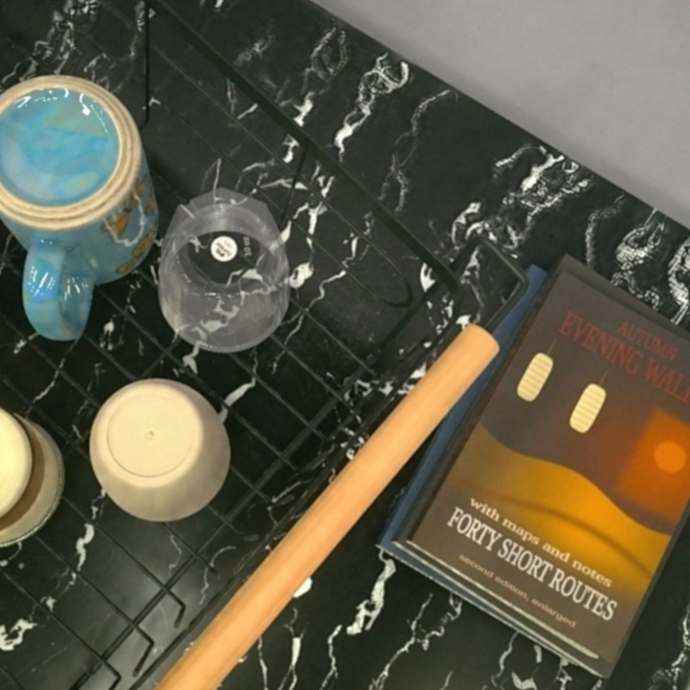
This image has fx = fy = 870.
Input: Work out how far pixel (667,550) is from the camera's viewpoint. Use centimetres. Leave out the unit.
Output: 54.7
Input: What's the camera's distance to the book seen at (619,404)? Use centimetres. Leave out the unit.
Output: 54.0
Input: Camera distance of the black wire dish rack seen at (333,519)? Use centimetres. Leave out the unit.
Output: 35.9
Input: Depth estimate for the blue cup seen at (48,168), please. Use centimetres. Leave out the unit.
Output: 43.9
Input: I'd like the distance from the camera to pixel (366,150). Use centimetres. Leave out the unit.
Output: 61.4
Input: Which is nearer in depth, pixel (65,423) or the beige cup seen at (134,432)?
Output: beige cup seen at (134,432)
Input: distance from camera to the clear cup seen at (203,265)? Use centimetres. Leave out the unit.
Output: 46.7
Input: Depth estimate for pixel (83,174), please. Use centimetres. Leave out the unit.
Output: 44.0
